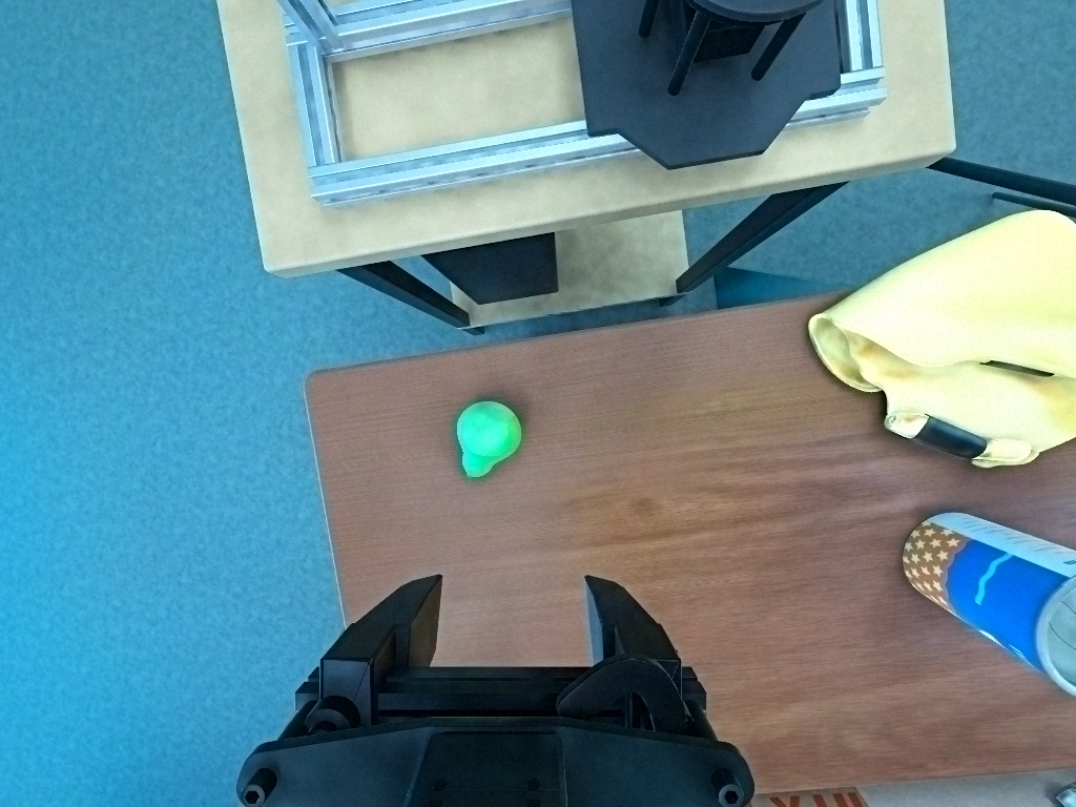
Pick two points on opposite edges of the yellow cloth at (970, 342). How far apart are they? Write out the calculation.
Real size: about 13.9 cm
Opposite edges: (928, 251), (1027, 462)
Apparent size = sqrt((1027 - 928)^2 + (462 - 251)^2) = 233 px
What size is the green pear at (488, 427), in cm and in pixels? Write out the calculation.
Real size: about 4.0 cm
Opposite edges: (484, 401), (494, 464)
Apparent size = sqrt((494 - 484)^2 + (464 - 401)^2) = 64 px
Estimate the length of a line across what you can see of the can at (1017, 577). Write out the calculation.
Real size: about 5.9 cm
Opposite edges: (980, 632), (1043, 540)
Apparent size = sqrt((1043 - 980)^2 + (632 - 540)^2) = 112 px
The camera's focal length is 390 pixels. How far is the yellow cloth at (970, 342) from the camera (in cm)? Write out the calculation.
Distance = focal length * real size / apparent size = 390 * 13.9 / 233 = 23.3 cm
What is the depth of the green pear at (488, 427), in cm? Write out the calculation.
Distance = focal length * real size / apparent size = 390 * 4.0 / 64 = 24.4 cm
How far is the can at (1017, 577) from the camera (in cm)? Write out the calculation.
Distance = focal length * real size / apparent size = 390 * 5.9 / 112 = 20.5 cm
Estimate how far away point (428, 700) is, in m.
0.094
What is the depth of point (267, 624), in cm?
105.4
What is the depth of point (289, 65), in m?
0.292
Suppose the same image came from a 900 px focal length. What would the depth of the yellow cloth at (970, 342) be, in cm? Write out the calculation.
Distance = focal length * real size / apparent size = 900 * 13.9 / 233 = 53.7 cm
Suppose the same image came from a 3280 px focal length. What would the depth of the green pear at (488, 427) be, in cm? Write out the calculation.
Distance = focal length * real size / apparent size = 3280 * 4.0 / 64 = 205.0 cm
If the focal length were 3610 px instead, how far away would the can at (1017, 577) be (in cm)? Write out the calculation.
Distance = focal length * real size / apparent size = 3610 * 5.9 / 112 = 190.2 cm
